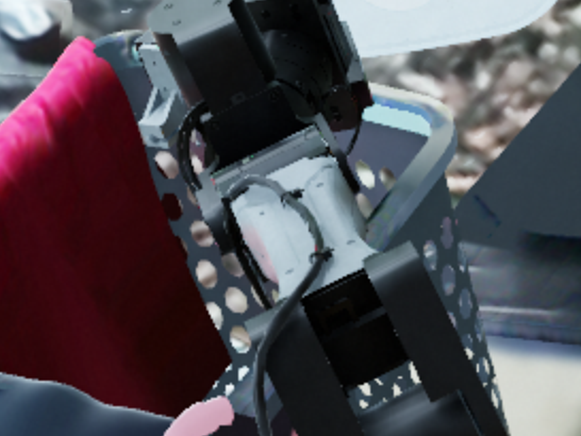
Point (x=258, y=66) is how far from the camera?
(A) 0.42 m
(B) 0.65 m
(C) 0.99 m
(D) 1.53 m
D
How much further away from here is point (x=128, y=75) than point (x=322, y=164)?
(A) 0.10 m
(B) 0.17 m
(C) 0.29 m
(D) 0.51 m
D
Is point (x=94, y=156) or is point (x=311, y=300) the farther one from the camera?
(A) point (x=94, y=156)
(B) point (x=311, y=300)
A
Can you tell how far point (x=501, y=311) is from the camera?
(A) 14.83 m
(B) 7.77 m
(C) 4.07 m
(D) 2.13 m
D
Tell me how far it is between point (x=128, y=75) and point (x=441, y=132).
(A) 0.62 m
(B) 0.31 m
B
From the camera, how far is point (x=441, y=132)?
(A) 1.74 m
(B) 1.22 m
A
